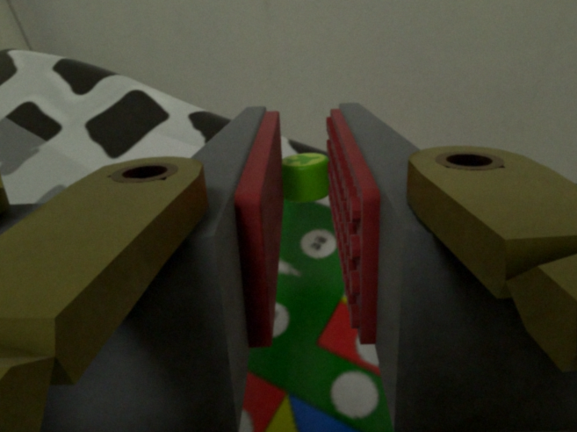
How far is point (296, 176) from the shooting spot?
101 mm

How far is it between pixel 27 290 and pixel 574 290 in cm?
2.7

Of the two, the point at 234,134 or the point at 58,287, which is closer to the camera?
the point at 58,287

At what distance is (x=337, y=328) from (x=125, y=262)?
9.0cm

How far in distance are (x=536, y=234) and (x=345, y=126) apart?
6.0cm

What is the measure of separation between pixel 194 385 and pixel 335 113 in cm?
6.6

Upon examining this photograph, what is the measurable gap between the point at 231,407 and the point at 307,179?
0.06 m

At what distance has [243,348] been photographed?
0.06m

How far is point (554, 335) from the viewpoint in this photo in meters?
0.02

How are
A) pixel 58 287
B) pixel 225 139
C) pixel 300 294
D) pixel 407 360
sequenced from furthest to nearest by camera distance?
pixel 300 294 > pixel 225 139 > pixel 407 360 > pixel 58 287

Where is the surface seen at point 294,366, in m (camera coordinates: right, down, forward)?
(0.001, 0.035, 0.105)

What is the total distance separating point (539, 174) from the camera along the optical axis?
0.04 metres

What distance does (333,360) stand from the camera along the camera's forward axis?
0.346 ft

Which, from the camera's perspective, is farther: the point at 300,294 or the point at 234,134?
the point at 300,294

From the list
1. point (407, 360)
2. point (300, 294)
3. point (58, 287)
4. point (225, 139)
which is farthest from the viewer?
point (300, 294)

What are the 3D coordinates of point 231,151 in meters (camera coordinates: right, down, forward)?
(-0.008, -0.009, 0.066)

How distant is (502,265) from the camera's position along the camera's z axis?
0.087 ft

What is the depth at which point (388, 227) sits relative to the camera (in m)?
0.05

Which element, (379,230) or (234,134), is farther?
(234,134)

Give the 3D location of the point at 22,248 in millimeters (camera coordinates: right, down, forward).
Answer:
(-16, 2, 28)

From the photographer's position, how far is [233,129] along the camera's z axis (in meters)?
0.08

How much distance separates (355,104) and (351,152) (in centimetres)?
3.6

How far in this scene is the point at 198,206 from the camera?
0.04m
